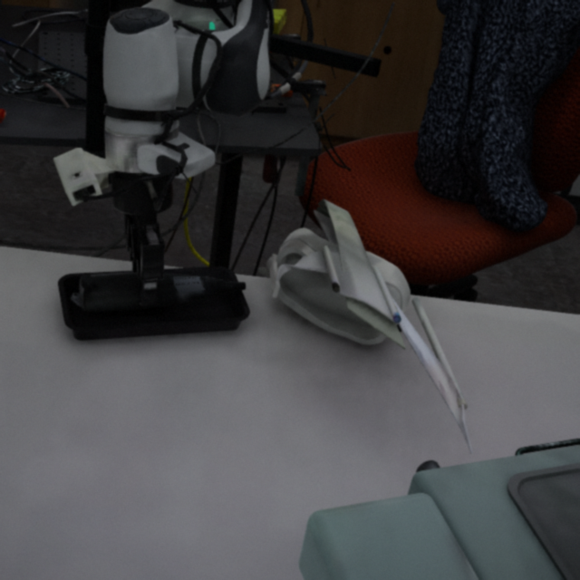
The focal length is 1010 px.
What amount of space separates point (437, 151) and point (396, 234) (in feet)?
0.840

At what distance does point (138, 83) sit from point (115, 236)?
1.738m

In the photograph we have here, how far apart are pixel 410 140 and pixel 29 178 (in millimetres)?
1220

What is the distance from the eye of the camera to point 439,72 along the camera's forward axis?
2.246 metres

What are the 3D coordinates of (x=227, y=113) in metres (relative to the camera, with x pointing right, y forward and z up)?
(-0.076, 1.239, 0.216)

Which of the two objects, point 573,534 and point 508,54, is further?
point 508,54

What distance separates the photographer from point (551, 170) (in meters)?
2.222

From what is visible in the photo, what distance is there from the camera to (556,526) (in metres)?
0.842

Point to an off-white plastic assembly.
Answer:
(312, 263)

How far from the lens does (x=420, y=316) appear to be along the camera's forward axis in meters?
1.295

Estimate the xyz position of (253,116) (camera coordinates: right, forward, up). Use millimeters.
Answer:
(-68, 1879, 322)

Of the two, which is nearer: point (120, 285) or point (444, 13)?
point (120, 285)

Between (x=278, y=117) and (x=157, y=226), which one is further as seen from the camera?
(x=278, y=117)

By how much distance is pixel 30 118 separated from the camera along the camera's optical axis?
1.754 meters

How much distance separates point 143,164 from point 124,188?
0.291 feet

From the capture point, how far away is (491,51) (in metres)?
2.198

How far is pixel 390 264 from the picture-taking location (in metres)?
1.325

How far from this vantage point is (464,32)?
2.213 m
